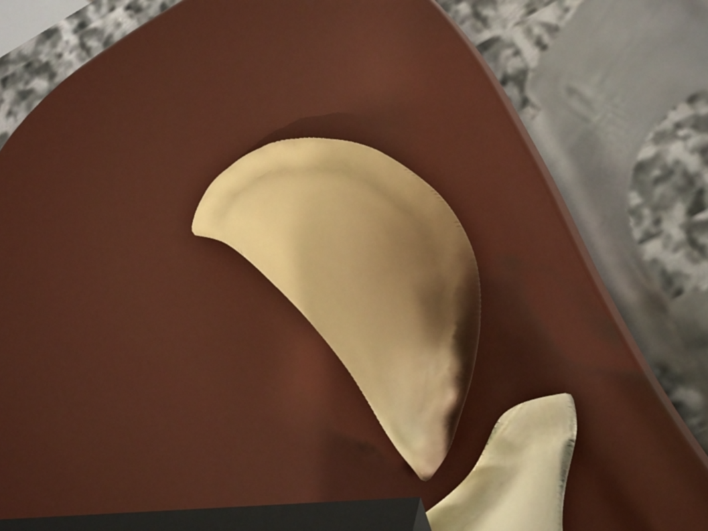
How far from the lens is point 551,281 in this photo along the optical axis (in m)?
0.304

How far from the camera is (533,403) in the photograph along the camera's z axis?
28.8 cm

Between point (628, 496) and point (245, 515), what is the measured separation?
205 mm

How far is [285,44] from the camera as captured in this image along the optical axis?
1.137ft

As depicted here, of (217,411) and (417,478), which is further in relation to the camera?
(217,411)

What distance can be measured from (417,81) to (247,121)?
1.96 inches

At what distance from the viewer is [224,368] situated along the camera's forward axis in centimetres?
32.6

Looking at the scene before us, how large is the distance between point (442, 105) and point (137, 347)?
0.348 feet

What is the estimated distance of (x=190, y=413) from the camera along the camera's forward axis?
1.070 ft

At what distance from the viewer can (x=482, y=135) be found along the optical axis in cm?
32.0

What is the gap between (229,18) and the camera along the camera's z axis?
355 millimetres

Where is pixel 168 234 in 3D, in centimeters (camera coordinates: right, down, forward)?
(-5.2, -0.9, 34.3)

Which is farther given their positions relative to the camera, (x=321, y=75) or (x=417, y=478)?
(x=321, y=75)

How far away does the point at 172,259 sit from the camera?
340mm

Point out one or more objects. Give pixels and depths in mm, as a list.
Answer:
- empanada (347,199): 306 mm

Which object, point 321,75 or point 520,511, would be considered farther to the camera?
point 321,75

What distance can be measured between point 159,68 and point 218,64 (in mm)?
19

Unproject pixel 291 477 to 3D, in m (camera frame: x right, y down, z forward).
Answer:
(-0.016, 0.054, 0.312)
